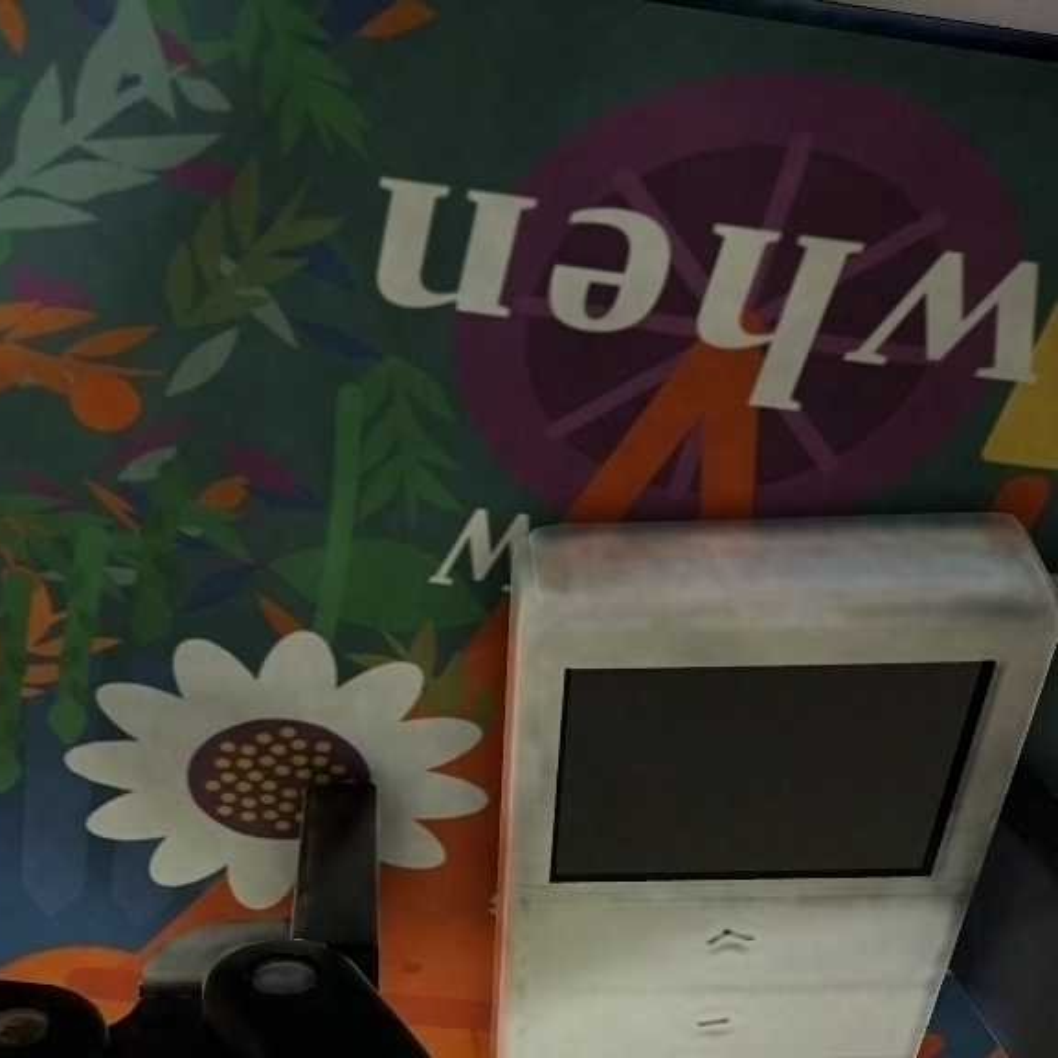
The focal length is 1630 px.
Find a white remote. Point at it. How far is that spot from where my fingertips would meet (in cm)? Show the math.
Where the fingertips would meet: at (656, 838), depth ≈ 16.8 cm
White remote: at (768, 849), depth ≈ 14.5 cm
Forward = object depth - fingertip depth = 14.5 - 16.8 = -2.3 cm
Right of the fingertips ≈ 0.6 cm
Down from the fingertips ≈ -0.3 cm
Total distance = √(forward² + right² + down²) = √((-2.3)² + 0.6² + (-0.3)²) = 2.4 cm
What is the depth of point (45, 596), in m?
0.141
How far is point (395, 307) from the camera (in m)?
0.122
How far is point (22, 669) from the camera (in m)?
0.146
